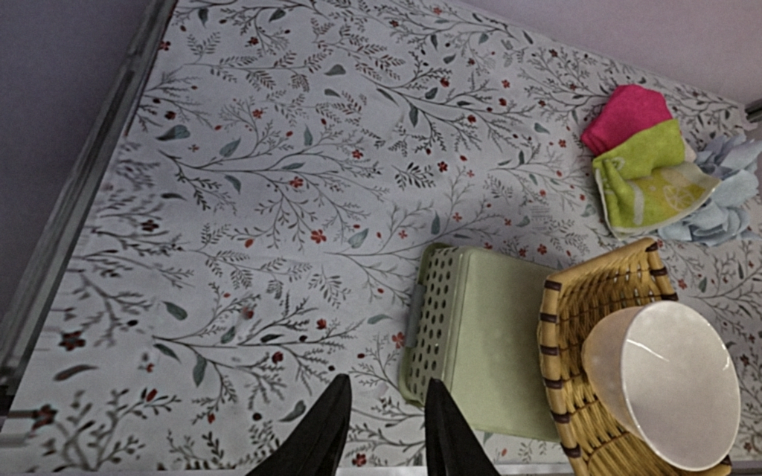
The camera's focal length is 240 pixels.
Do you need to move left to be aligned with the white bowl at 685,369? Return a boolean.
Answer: False
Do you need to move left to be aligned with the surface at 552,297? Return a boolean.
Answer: False
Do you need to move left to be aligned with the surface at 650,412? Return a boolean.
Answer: False
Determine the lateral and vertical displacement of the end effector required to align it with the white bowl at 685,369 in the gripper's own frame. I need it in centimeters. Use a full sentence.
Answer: To line the gripper up with the white bowl at 685,369 in its own frame, it should move 26.2 centimeters right and 9.9 centimeters down.
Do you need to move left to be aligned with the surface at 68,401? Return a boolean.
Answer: True
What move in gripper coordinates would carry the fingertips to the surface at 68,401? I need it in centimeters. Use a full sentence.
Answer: Using the gripper's own axes, the move from the fingertips to the surface at 68,401 is 30.4 centimeters left, 13.8 centimeters down and 7.5 centimeters forward.
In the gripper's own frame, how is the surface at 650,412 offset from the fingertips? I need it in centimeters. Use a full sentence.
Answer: In the end effector's frame, the offset from the fingertips to the surface at 650,412 is 22.9 centimeters right, 13.3 centimeters down and 10.0 centimeters forward.
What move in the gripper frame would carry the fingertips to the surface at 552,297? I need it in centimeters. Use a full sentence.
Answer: In the end effector's own frame, reaching the surface at 552,297 takes a move of 13.3 centimeters right, 3.2 centimeters down and 11.8 centimeters forward.
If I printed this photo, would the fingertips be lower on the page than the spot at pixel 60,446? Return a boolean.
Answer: False.
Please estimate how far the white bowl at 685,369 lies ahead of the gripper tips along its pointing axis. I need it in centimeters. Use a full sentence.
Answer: Projected onto the approach axis, the distance from the fingertips to the white bowl at 685,369 comes to 11.8 centimeters.
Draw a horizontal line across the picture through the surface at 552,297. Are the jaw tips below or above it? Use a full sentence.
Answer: In the picture, the jaw tips are below the surface at 552,297.
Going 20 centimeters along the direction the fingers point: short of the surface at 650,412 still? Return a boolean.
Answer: False
